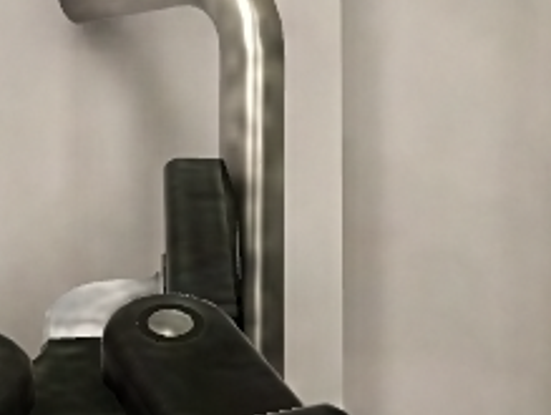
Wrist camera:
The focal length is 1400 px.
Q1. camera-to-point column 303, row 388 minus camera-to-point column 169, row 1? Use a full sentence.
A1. Measured from the camera, point column 303, row 388 sits behind point column 169, row 1 by 2.2 inches.

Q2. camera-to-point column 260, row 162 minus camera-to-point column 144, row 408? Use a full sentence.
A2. Measured from the camera, point column 260, row 162 sits behind point column 144, row 408 by 1.9 inches.

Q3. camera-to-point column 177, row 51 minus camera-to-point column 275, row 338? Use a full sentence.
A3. Measured from the camera, point column 177, row 51 sits behind point column 275, row 338 by 1.7 inches.

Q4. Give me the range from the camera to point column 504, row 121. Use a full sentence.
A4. The z-distance from the camera to point column 504, row 121 is 16.9 inches.

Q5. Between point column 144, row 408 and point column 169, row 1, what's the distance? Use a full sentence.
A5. Measured point to point, point column 144, row 408 and point column 169, row 1 are 2.8 inches apart.

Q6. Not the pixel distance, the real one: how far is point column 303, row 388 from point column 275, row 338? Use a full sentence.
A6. Measured point to point, point column 303, row 388 and point column 275, row 338 are 2.8 inches apart.

